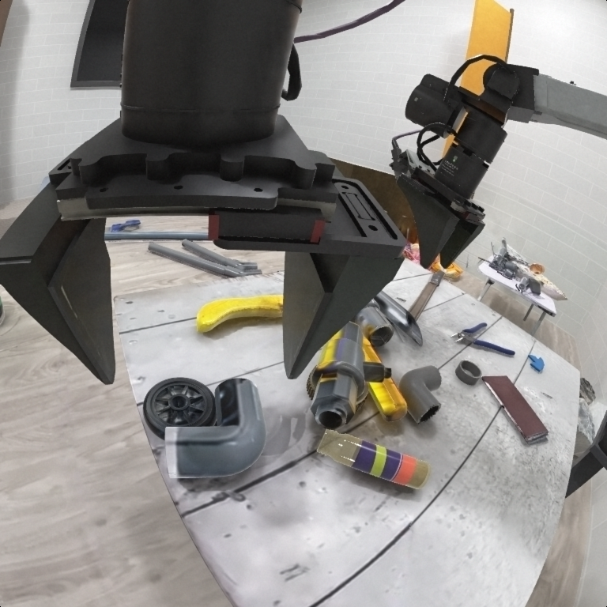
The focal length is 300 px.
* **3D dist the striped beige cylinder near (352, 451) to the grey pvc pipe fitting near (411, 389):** 9.3 cm
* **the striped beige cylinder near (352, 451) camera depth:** 18.9 cm
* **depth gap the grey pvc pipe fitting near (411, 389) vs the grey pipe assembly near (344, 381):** 4.6 cm
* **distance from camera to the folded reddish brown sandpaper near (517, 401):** 28.2 cm
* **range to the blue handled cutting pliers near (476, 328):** 42.2 cm
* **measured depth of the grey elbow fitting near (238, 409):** 18.6 cm
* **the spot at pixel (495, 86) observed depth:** 21.4 cm
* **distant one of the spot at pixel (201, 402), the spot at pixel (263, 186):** the spot at pixel (201, 402)
